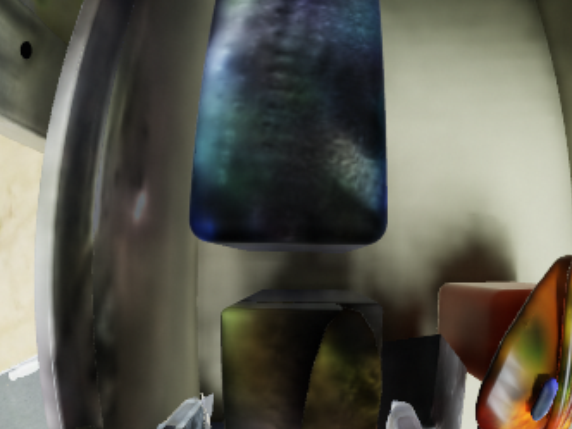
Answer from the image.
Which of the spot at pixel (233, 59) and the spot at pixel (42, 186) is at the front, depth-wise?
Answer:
The spot at pixel (42, 186).
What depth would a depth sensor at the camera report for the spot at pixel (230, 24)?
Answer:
About 16.6 cm.
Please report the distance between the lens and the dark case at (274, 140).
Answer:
About 15.6 cm.
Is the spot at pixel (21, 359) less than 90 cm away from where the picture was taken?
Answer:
Yes.
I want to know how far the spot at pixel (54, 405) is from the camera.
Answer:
About 9.8 cm.
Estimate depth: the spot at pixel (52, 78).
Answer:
About 12.1 cm.
